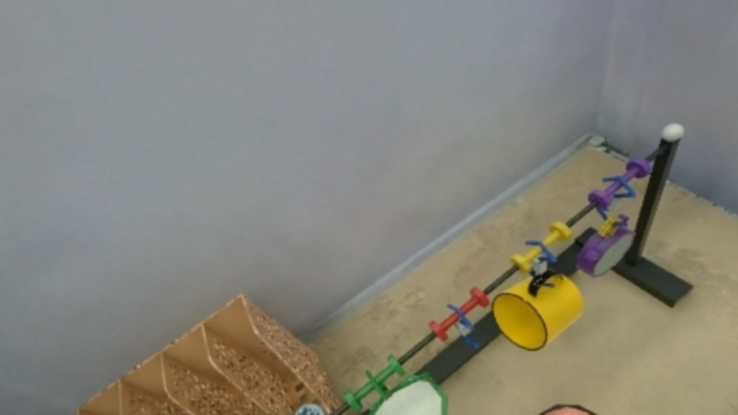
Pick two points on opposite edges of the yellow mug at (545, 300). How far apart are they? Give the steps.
Physical size ≈ 12.2 cm
Opposite edges: (502, 334), (572, 281)
Apparent size = √((572 − 502)² + (334 − 281)²) = 88 px
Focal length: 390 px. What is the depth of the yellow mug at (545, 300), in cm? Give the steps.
Distance from the camera = focal length × physical size / apparent size = 390 × 12.2 / 88 = 54.1 cm
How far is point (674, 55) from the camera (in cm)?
63.8
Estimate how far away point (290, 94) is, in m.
0.540
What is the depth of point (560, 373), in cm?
64.2
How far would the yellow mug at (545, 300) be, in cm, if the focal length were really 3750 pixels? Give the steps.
Distance from the camera = focal length × physical size / apparent size = 3750 × 12.2 / 88 = 519.9 cm
